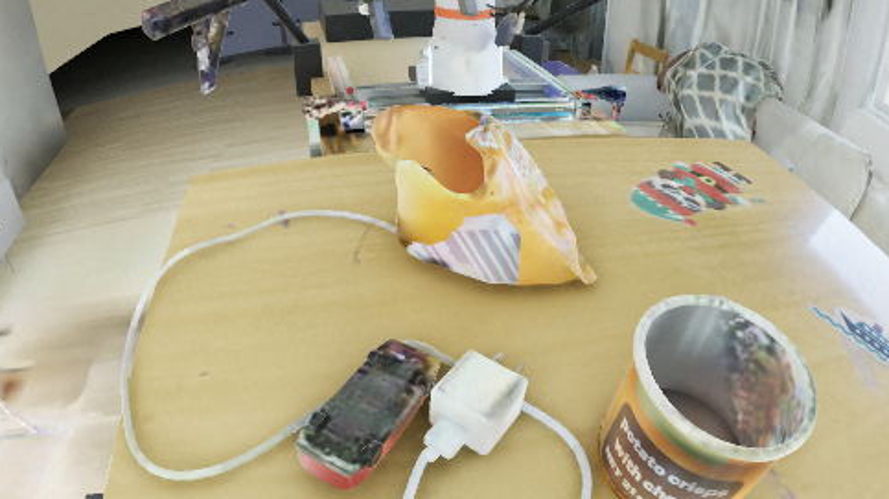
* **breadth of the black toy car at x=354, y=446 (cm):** 3
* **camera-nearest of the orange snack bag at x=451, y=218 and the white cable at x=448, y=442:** white cable
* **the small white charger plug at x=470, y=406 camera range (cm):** 20
